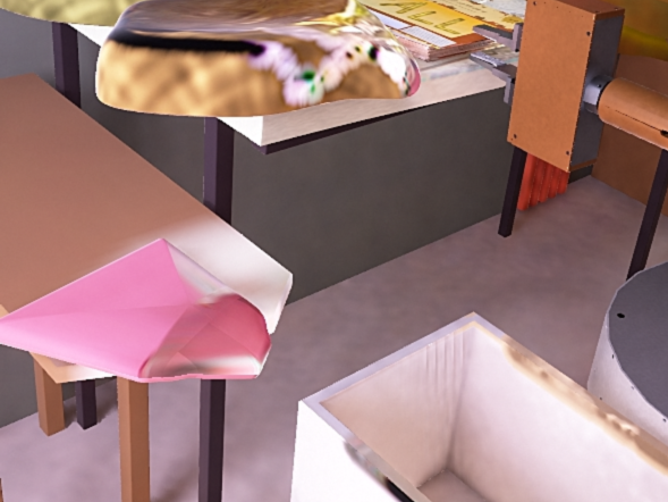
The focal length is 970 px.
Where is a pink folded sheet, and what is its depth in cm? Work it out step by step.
Position in the image: (162, 324)
Endpoints: (4, 316), (256, 306)
Span in pixels = sqrt((256 - 4)^2 + (316 - 306)^2) = 252 px
Physical span: about 21.0 cm
Depth = focal length * physical span / span in pixels = 970 * 21.0 / 252 = 80.8 cm
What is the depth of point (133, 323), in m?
0.828
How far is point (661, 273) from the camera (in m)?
1.596
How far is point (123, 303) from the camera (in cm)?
84.8
